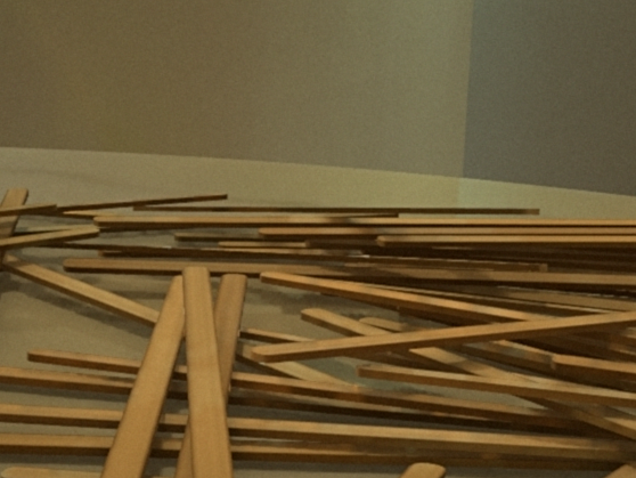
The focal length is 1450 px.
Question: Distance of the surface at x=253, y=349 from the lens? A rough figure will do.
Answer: 8 inches

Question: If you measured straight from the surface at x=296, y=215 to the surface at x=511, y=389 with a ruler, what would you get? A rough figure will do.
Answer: 7 inches

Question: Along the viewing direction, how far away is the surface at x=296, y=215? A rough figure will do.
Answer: 15 inches

